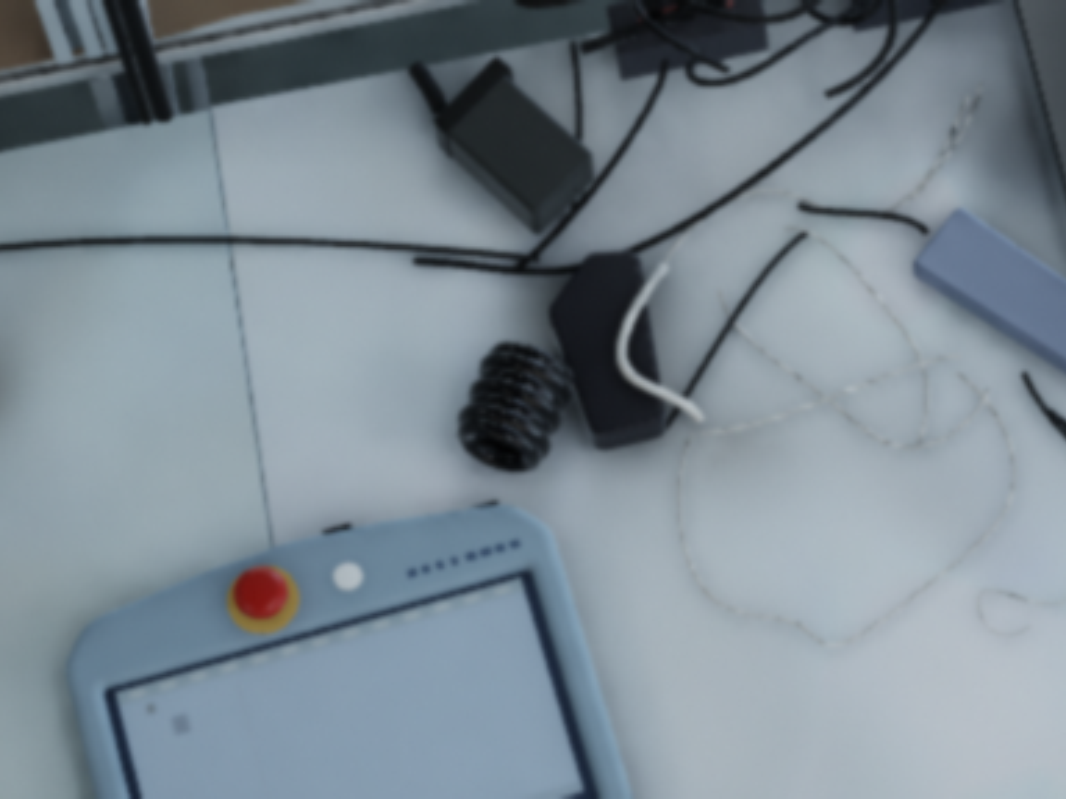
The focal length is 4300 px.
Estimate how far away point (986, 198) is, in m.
2.67
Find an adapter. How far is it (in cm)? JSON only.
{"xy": [523, 140], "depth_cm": 266.7}
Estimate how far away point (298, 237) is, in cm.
268.7
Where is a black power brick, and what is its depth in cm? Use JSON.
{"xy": [587, 314], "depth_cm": 262.1}
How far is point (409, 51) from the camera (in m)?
3.42
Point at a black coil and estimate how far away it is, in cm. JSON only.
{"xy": [517, 392], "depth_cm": 256.4}
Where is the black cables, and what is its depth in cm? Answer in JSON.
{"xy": [825, 23], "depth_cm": 265.0}
